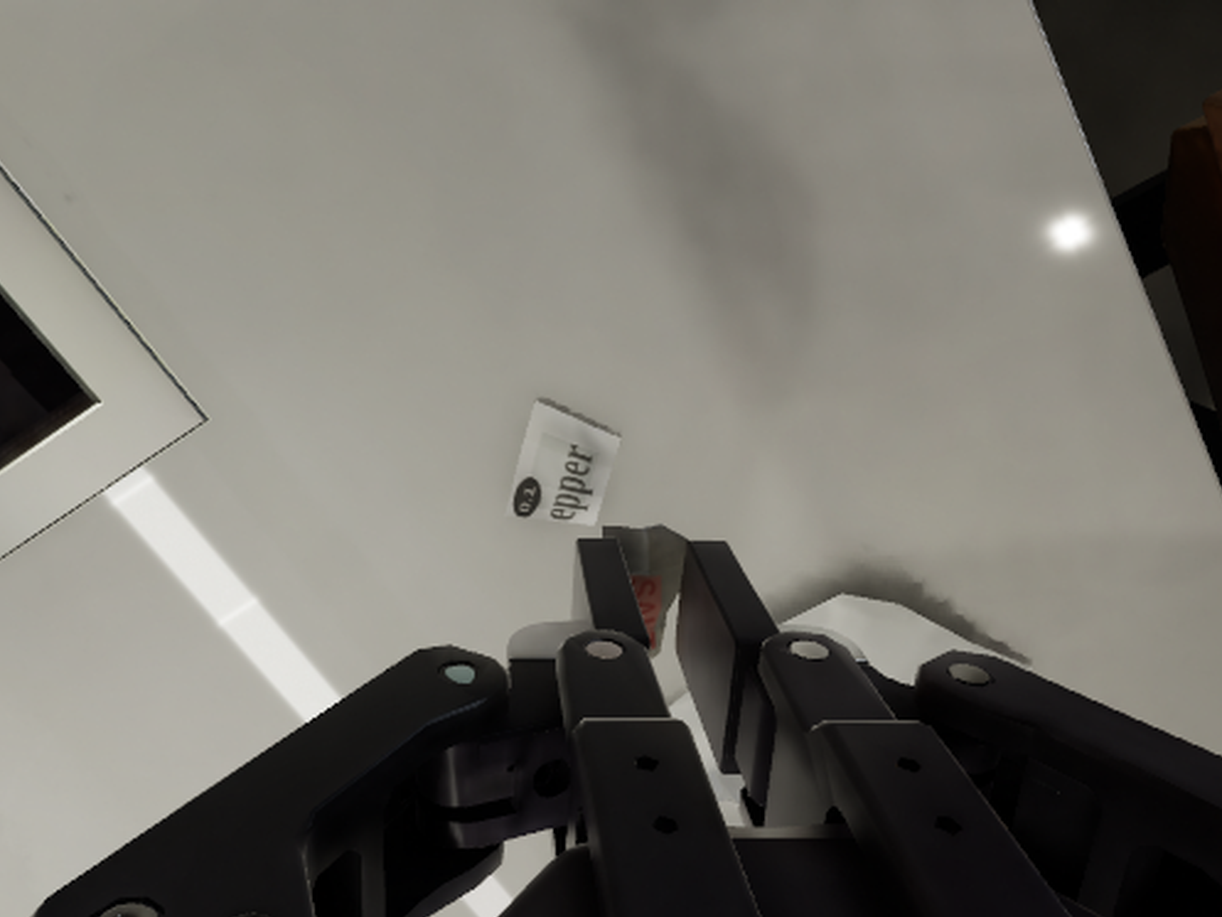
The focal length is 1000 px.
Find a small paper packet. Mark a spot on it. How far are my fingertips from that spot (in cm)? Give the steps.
Where the fingertips would meet: pixel (645, 593), depth ≈ 17.2 cm
Small paper packet: pixel (556, 460), depth ≈ 23.8 cm
Forward = object depth - fingertip depth = 23.8 - 17.2 = 6.6 cm
Right of the fingertips ≈ -1.4 cm
Down from the fingertips ≈ -2.5 cm
Total distance = √(forward² + right² + down²) = √(6.6² + (-1.4)² + (-2.5)²) = 7.2 cm
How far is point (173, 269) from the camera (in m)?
0.217
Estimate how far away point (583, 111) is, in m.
0.214
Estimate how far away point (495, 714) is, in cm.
11.6
